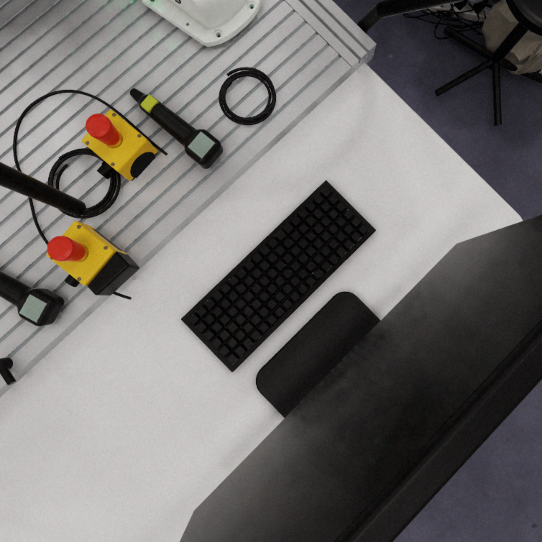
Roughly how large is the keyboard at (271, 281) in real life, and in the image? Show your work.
True size ≈ 35.9 cm
Edge pixels: (206, 345), (351, 204)
Size in the image = sqrt((351 - 206)^2 + (345 - 204)^2) = 202 px
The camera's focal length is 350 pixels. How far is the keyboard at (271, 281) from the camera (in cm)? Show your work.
Distance = focal length * true size / size in the image = 350 * 35.9 / 202 = 62.2 cm
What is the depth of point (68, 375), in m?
0.612
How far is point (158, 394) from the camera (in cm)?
61.5
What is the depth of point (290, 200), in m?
0.648
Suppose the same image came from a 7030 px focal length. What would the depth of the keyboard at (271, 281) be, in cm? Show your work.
Distance = focal length * true size / size in the image = 7030 * 35.9 / 202 = 1249.4 cm
